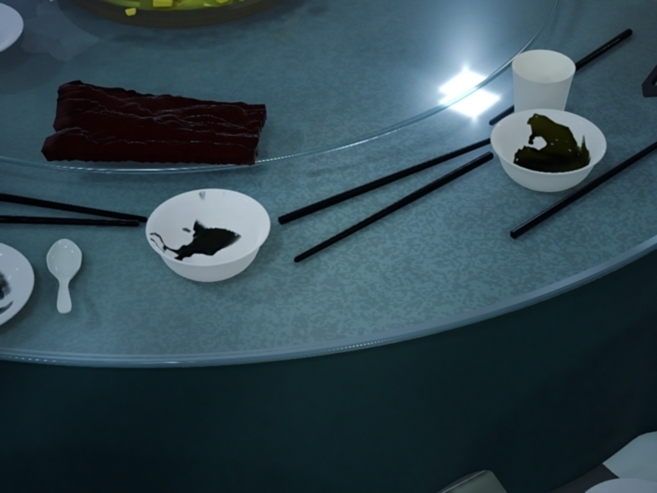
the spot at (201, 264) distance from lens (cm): 126
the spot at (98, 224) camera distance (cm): 138
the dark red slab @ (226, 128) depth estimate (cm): 144
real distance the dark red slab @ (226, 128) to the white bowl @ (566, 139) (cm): 36
